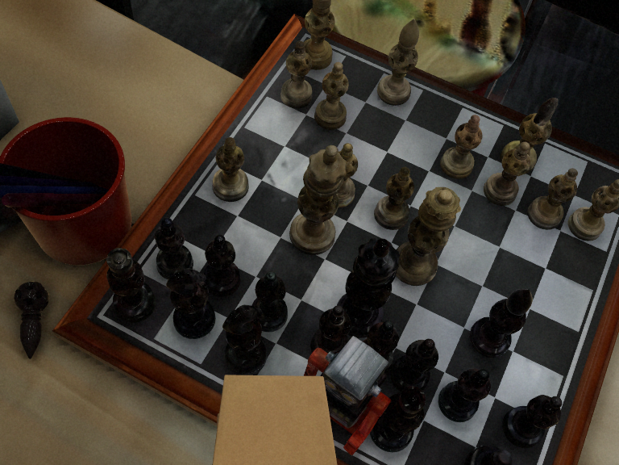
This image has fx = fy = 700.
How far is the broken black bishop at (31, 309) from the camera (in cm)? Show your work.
Actual size ≈ 5.7 cm
Opposite edges: (31, 280), (31, 358)
Size in pixels = 358 − 280 = 78 px
Distance = focal length × actual size ÷ size in pixels = 700 × 5.7 ÷ 78 = 51.2 cm
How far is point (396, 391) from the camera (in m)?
0.507
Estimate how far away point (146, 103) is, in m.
0.640
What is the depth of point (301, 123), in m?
0.618
